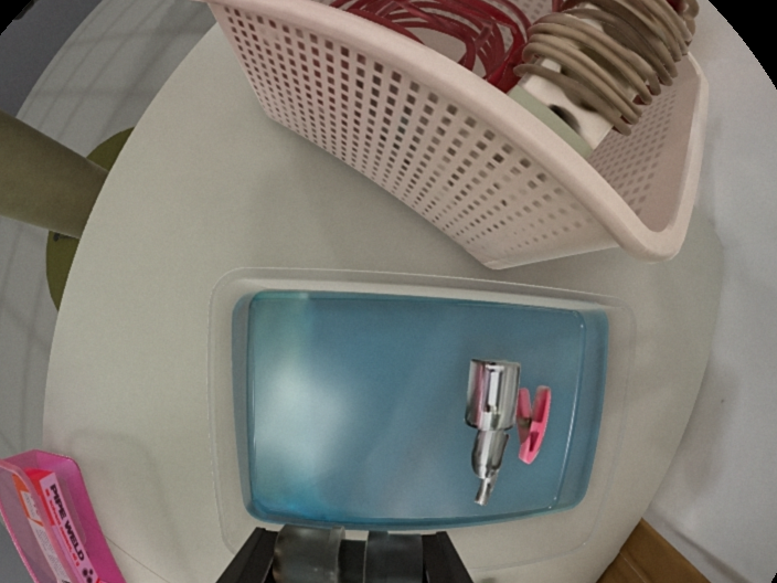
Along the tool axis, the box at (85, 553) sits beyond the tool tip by 0.042 metres.
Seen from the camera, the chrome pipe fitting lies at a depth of 0.171 metres.
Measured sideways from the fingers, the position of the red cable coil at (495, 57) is 0.102 metres to the right.
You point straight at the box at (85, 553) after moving 0.260 metres to the left and 0.113 metres down.
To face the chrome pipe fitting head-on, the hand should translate 0.078 metres to the right and 0.057 metres up.
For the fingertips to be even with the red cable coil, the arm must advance 0.051 metres.
